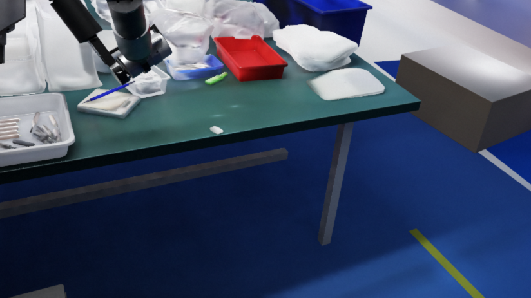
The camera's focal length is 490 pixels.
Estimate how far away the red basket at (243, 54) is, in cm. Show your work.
Real span ≈ 20.6 cm
Edge pixels: (221, 59), (280, 56)
Span in the image = √((280 − 221)² + (59 − 56)²) = 59 px
Depth = focal length × real span ÷ span in the image = 490 × 20.6 ÷ 59 = 171.1 cm
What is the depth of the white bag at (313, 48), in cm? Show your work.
Real span ≈ 29.4 cm
Edge pixels: (273, 37), (351, 60)
Span in the image = √((351 − 273)² + (60 − 37)²) = 81 px
Depth = focal length × real span ÷ span in the image = 490 × 29.4 ÷ 81 = 177.9 cm
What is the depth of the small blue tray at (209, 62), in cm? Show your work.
Real span ≈ 17.4 cm
Edge pixels: (166, 70), (222, 64)
Span in the image = √((222 − 166)² + (70 − 64)²) = 56 px
Depth = focal length × real span ÷ span in the image = 490 × 17.4 ÷ 56 = 152.2 cm
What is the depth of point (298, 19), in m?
1.91
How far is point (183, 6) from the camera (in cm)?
172.2
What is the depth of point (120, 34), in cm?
90.0
